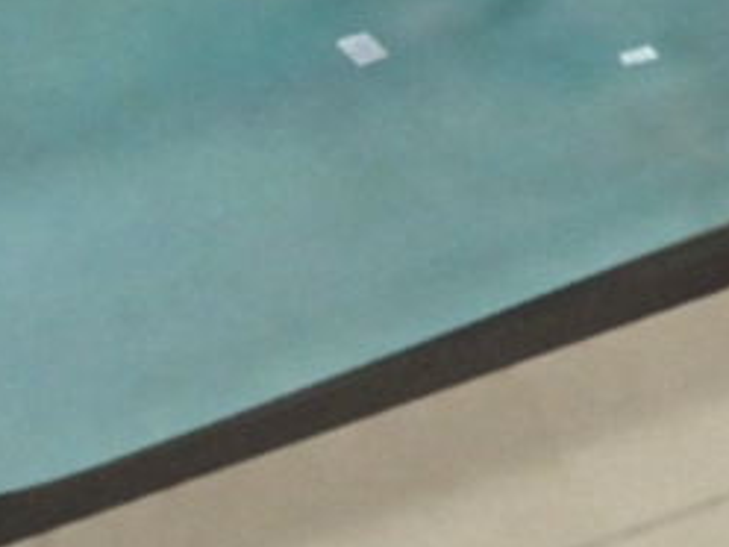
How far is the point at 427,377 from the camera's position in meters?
0.84

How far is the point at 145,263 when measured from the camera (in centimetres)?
89.3

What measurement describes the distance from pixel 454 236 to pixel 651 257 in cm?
9.7

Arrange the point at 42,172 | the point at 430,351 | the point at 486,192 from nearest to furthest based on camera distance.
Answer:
the point at 430,351 → the point at 486,192 → the point at 42,172

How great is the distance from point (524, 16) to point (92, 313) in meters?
0.30

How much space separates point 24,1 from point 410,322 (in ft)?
1.22

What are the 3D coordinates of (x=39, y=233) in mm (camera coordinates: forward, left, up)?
(919, 174, 21)

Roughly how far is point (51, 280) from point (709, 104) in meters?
0.35

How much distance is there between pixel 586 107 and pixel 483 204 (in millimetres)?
86

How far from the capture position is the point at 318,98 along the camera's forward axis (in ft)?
3.15

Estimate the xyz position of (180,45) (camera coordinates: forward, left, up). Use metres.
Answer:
(1.008, 0.108, 0.134)

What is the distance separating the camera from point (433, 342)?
2.733 feet

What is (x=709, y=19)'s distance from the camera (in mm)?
959

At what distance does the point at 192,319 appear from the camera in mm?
863

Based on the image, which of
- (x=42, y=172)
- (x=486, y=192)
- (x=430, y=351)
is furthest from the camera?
(x=42, y=172)

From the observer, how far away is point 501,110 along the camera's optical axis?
3.063 ft

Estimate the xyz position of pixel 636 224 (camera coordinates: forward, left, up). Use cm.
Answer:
(86.5, -13.3, 2.4)

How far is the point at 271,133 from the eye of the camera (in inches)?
37.25

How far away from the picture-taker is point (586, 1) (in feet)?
3.23

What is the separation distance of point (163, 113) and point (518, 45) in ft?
0.66

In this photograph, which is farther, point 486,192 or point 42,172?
point 42,172
